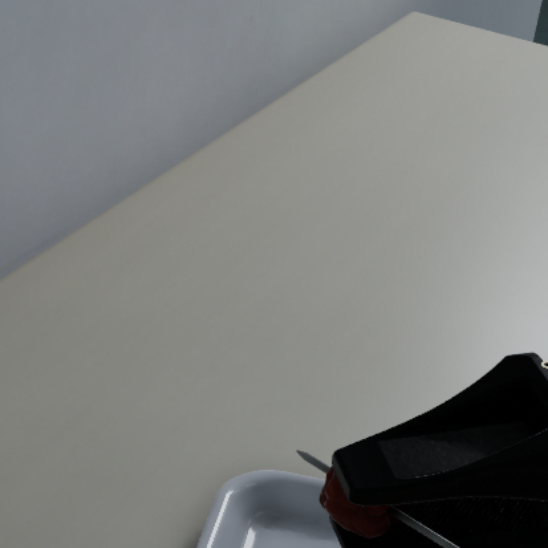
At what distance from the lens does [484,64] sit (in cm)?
112.6

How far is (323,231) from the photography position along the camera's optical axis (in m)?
0.833

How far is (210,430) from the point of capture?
0.641 metres

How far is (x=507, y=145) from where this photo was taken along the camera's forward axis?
98.3 centimetres

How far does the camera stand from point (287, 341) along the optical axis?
2.355 feet

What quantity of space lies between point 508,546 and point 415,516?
1.22 inches

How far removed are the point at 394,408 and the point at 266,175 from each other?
10.47 inches

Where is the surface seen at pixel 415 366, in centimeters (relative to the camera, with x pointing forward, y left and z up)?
(71.0, -7.7, -5.0)

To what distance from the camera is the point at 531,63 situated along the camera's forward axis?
1141 millimetres

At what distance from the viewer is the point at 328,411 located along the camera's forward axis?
2.181 ft

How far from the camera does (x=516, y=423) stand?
0.422 metres

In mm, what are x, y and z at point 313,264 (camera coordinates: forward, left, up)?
(795, -24, 5)

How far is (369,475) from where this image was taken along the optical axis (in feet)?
1.307

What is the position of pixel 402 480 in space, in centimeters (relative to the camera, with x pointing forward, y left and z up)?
(39.5, -3.9, -6.3)
